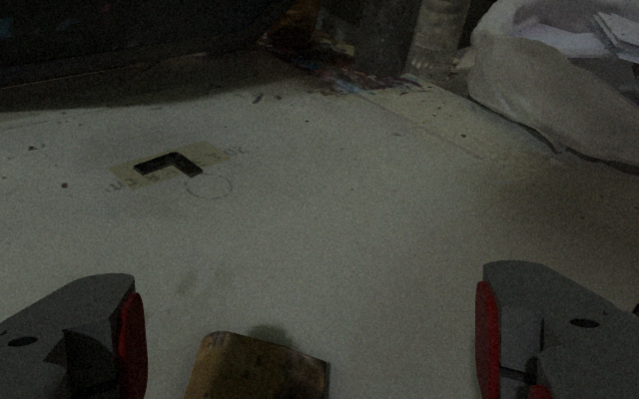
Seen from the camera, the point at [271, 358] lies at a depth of 31.1 cm.
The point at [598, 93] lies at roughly 62.8 cm from the camera.
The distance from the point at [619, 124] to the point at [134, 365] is 61.3 cm.
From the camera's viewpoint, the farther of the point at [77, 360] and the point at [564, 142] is the point at [564, 142].
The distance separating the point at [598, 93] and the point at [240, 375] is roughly 52.4 cm.
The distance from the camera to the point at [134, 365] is 15.3 cm.
